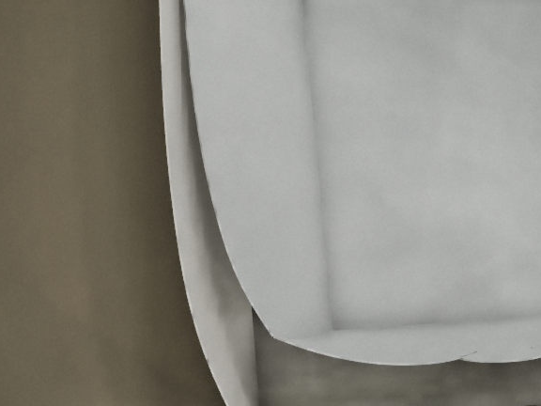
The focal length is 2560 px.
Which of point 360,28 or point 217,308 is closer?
point 217,308

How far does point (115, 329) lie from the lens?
1.750ft

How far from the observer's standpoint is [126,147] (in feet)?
1.79

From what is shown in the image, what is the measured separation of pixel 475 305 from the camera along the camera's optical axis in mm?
531

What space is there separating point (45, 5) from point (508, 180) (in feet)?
0.35

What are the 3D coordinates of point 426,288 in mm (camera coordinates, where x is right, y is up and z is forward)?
(33, -18, 532)

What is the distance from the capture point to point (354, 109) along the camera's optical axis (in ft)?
1.78

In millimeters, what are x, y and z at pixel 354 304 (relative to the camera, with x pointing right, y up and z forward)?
(17, -21, 531)

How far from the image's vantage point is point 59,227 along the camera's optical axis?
0.54 meters

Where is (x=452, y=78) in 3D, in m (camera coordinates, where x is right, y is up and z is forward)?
(0.039, 0.027, 0.545)

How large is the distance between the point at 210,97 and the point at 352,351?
60mm

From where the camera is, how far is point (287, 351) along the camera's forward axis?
1.742ft

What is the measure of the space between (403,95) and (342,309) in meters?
0.05

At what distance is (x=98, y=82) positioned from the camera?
0.55 metres

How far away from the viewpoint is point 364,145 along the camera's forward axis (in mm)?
540

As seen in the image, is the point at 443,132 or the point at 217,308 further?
the point at 443,132

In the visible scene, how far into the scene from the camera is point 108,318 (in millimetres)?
534

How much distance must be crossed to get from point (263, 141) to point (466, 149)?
45 millimetres

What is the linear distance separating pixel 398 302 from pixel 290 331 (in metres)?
0.04

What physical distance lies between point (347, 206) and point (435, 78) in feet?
0.11
